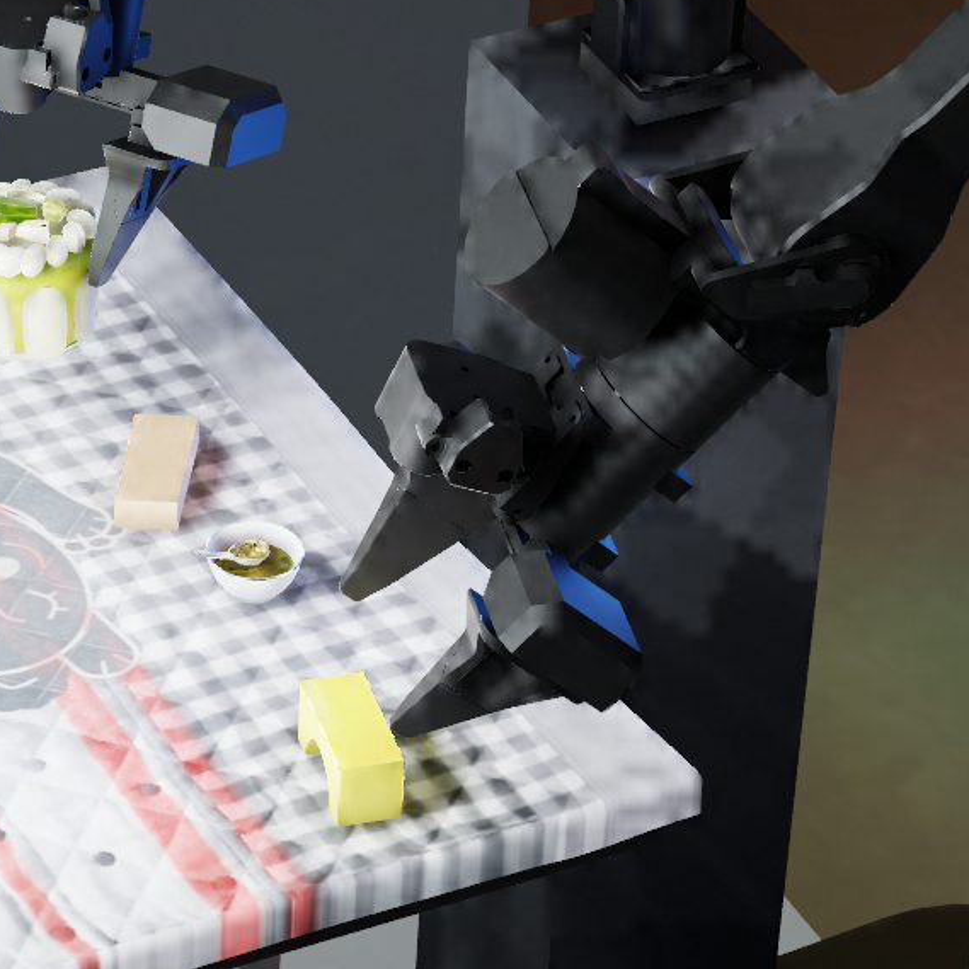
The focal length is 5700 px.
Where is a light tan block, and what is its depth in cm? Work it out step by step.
Location: (164, 436)
Edge pixels: (122, 464), (188, 479)
Size in pixels = √((188 - 122)² + (479 - 464)²) = 68 px
Actual size ≈ 2.9 cm
Distance = focal length · actual size / size in pixels = 5700 · 2.9 / 68 = 243.1 cm
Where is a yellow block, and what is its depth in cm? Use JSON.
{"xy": [365, 762], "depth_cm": 224.8}
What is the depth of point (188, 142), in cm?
235.9
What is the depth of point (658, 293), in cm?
215.9
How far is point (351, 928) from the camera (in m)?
2.263
